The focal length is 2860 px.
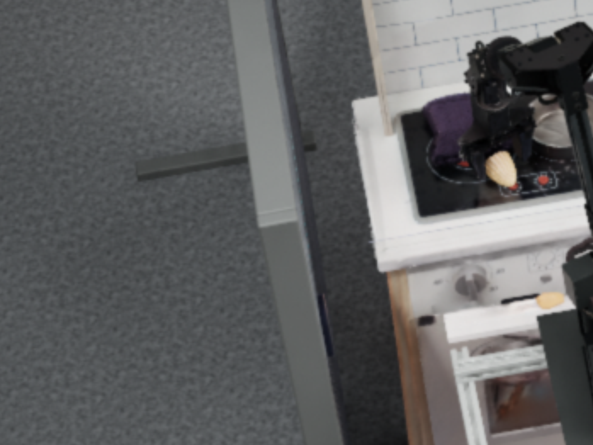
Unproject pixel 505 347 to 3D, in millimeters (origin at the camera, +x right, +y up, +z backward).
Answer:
(255, -153, -3483)

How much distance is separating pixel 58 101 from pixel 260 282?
1.819 feet

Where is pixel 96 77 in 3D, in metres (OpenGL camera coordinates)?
(-0.323, 0.234, -4.616)

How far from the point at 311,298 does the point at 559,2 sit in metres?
0.554

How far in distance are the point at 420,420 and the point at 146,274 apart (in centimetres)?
83.0

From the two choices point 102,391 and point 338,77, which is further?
point 338,77

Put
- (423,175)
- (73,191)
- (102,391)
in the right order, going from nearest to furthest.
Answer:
(423,175) → (102,391) → (73,191)

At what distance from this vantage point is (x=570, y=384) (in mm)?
3164

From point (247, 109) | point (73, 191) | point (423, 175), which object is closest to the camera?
point (247, 109)

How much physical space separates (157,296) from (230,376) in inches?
8.11

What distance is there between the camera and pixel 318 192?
4.359 meters

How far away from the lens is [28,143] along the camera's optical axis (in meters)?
4.528

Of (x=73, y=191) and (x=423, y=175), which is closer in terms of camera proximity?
(x=423, y=175)

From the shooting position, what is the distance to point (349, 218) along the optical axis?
431.2 centimetres

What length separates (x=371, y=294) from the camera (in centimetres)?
419.5

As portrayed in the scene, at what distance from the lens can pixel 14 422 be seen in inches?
162.15

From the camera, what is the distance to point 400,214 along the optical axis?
11.153ft

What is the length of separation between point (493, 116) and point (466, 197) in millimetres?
123

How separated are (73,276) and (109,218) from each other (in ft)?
0.412

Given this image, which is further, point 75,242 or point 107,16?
point 107,16

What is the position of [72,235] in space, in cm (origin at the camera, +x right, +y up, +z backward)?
(-34.3, -1.9, -437.0)

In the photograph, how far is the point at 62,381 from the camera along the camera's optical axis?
4.161m

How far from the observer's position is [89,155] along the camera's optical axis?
4489 millimetres
